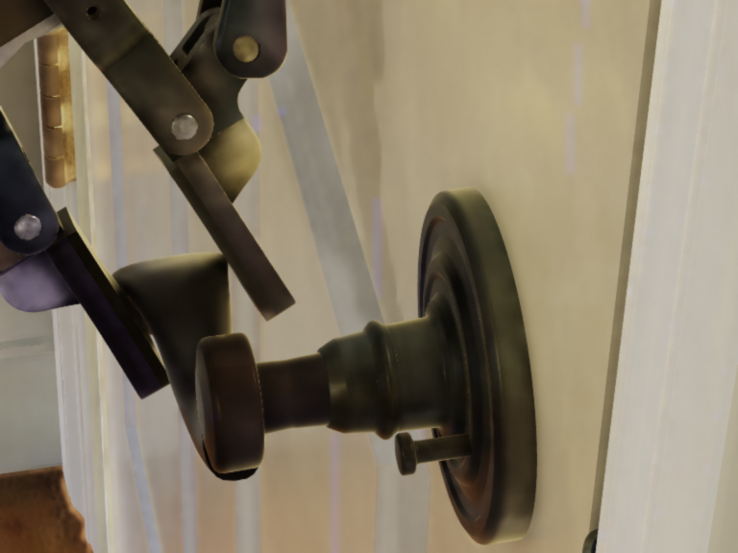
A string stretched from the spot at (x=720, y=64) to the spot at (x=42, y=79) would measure 1.12 m.
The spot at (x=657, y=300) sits 0.39 m from the camera.
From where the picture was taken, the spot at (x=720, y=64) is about 0.33 m away.
